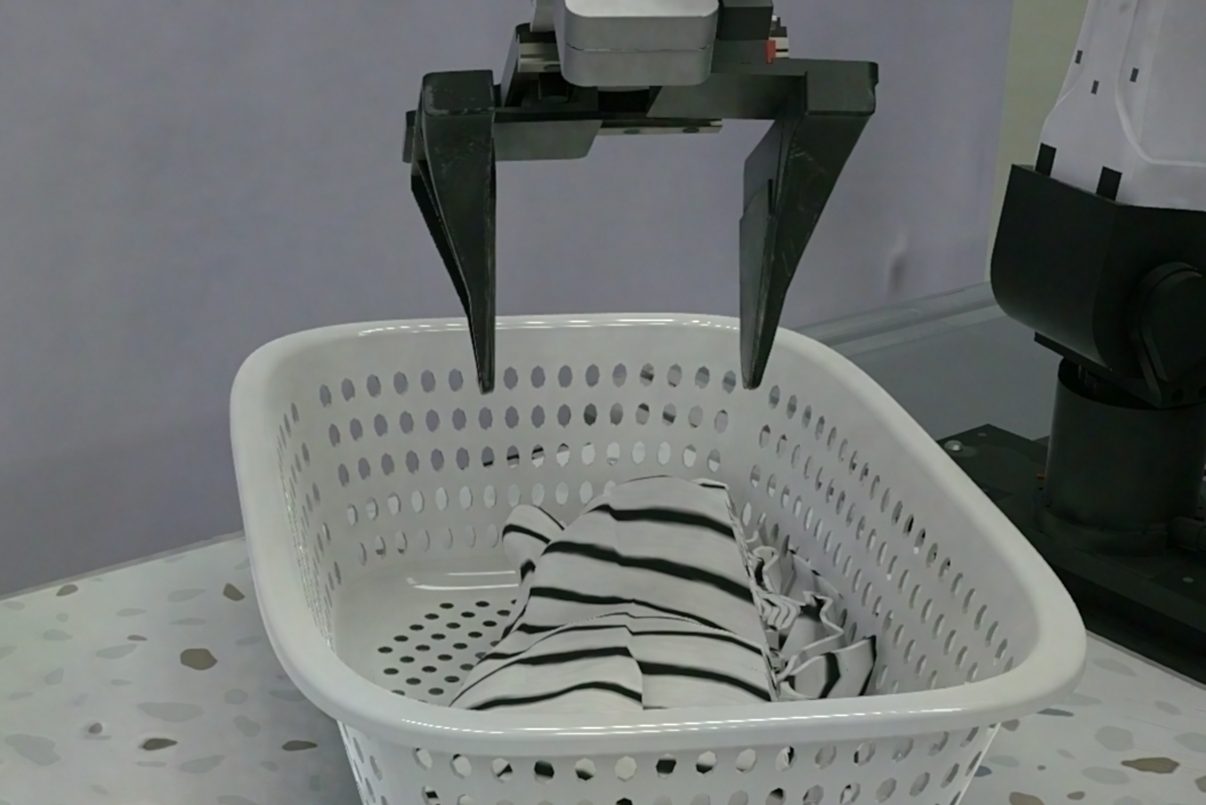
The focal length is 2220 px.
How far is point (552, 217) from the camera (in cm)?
107.6
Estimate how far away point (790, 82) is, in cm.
66.5
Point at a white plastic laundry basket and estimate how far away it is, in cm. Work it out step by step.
Location: (282, 541)
Endpoints: (251, 567), (1049, 567)
Apparent size = 1049 − 251 = 798 px
Actual size ≈ 24.5 cm
Depth = focal length × actual size ÷ apparent size = 2220 × 24.5 ÷ 798 = 68.2 cm
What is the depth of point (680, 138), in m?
1.112
